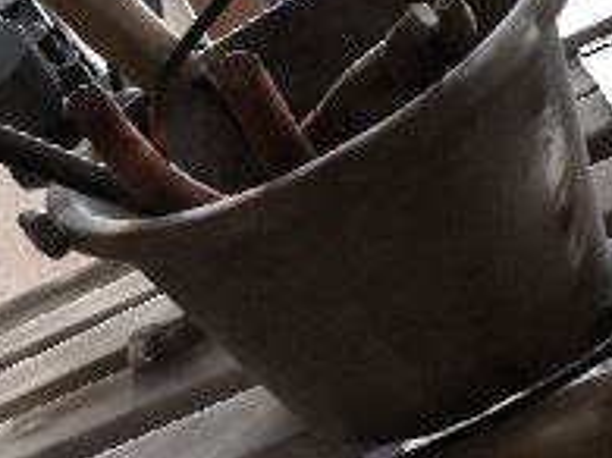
Q: Compute the depth of the wooden handled trowel at 145,39 in camera coordinates.
(A) 18.2 cm
(B) 49.2 cm
(C) 29.9 cm
(D) 80.9 cm
A: B
Q: From this vantage point, how far off is the dark grey rod at 64,164?
(A) 40.2 cm
(B) 26.6 cm
(C) 17.6 cm
(D) 11.6 cm
A: A
Q: What's the distance from my viewpoint to the orange handled pliers at 120,136?
(A) 30.2 cm
(B) 15.6 cm
A: A
